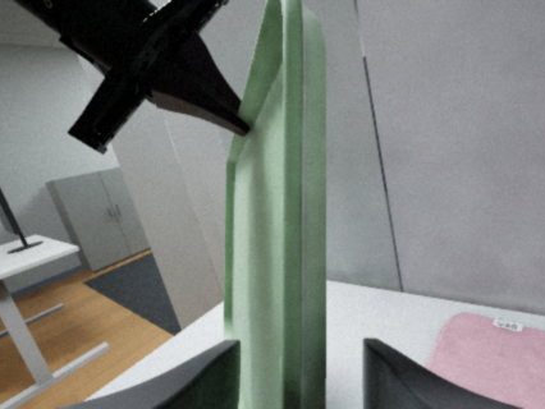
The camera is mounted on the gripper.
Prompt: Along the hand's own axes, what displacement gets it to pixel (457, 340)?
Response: right: 20.7 centimetres; down: 12.1 centimetres; forward: 29.6 centimetres

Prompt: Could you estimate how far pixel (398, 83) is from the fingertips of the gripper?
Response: ~44.0 centimetres

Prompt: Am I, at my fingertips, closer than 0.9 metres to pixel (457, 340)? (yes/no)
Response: yes

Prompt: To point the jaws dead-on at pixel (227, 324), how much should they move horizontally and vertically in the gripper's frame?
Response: left: 11.4 centimetres; down: 10.8 centimetres

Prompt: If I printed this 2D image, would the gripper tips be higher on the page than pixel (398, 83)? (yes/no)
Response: no

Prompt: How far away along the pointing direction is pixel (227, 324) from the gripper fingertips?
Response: ~32.0 centimetres

